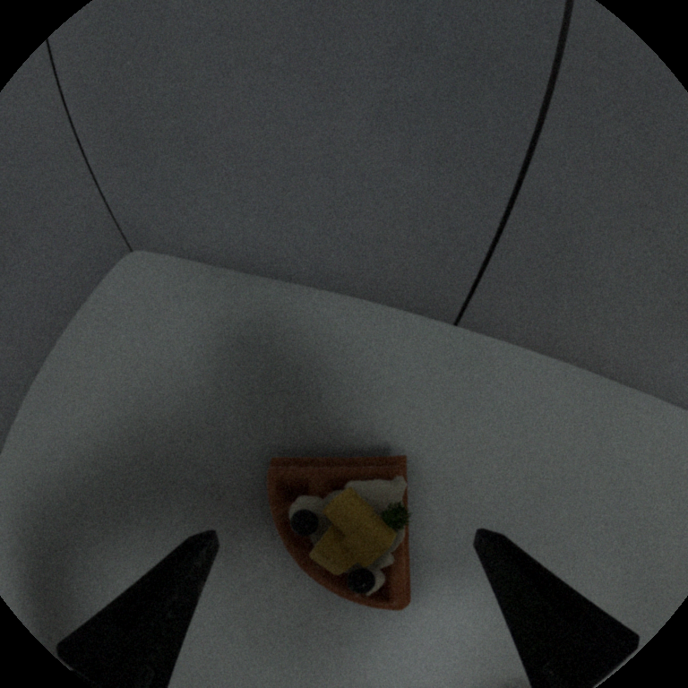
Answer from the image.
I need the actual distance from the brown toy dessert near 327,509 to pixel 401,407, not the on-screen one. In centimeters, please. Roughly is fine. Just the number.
10
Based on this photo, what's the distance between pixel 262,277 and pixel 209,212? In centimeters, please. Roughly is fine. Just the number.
8
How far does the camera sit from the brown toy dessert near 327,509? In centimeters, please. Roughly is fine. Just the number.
12
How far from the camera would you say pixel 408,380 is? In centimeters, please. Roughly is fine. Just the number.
21
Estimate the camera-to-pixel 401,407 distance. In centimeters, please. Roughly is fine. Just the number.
20
